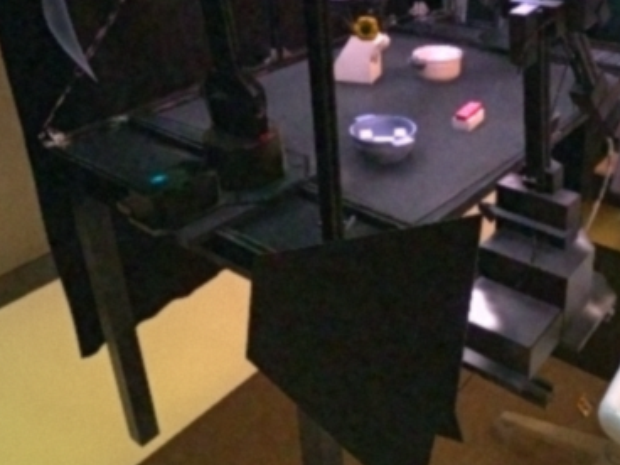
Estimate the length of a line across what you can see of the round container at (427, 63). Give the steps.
Physical span ≈ 12.7 cm
Edges: (408, 64), (461, 64)
Span in pixels = 461 − 408 = 53 px
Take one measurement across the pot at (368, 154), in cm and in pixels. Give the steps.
Physical span ≈ 11.1 cm
Edges: (352, 138), (414, 138)
Span in pixels = 414 − 352 = 62 px
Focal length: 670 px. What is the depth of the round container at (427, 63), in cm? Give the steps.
Distance = focal length × physical span / span in pixels = 670 × 12.7 / 53 = 160.5 cm
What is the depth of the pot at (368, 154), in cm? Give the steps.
Distance = focal length × physical span / span in pixels = 670 × 11.1 / 62 = 120.0 cm
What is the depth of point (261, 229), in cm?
100.7
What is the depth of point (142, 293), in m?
1.550
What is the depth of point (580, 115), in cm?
139.7
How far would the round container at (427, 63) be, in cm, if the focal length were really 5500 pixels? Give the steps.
Distance = focal length × physical span / span in pixels = 5500 × 12.7 / 53 = 1317.9 cm
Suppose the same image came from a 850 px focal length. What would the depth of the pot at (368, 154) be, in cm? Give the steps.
Distance = focal length × physical span / span in pixels = 850 × 11.1 / 62 = 152.2 cm
